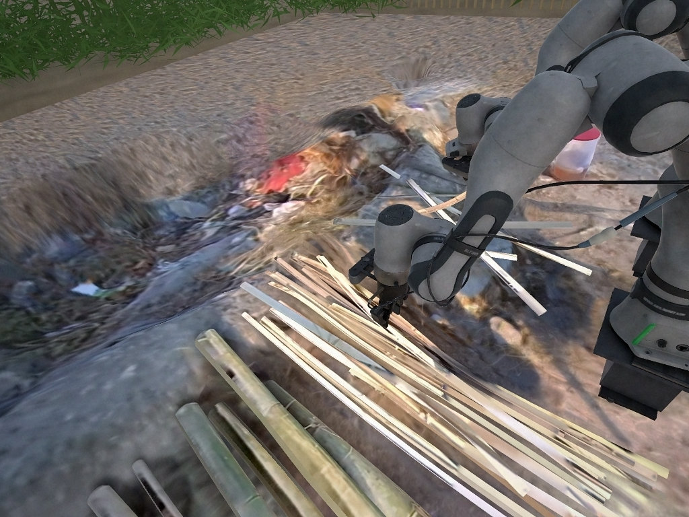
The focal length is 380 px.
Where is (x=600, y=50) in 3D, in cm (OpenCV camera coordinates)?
(36.1, -29.4, 53.6)

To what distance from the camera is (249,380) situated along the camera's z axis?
989 millimetres

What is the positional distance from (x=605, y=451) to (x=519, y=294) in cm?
45.0

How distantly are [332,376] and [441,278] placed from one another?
0.529m

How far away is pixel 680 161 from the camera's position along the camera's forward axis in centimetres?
58.0

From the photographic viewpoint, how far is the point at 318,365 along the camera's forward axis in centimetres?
109.4

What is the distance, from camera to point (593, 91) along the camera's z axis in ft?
1.686

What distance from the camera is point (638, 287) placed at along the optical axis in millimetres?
806

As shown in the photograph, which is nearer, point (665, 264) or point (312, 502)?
point (665, 264)

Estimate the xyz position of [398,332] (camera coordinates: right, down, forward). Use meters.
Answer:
(0.161, 0.219, 1.126)

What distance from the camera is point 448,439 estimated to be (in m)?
0.915

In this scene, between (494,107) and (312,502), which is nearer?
(312,502)

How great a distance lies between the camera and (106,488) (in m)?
0.919

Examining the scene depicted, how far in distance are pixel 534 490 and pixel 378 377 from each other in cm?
42.3

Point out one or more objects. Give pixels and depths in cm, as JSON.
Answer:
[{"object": "green bamboo pole", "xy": [211, 347], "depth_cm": 106.4}, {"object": "pale strip", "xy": [437, 410], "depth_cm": 94.8}, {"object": "loose split bamboo strip", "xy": [509, 452], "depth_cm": 87.2}]

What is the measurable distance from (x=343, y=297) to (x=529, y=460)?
649 millimetres

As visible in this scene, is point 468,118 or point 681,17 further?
point 468,118

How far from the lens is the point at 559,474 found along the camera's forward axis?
0.840 m
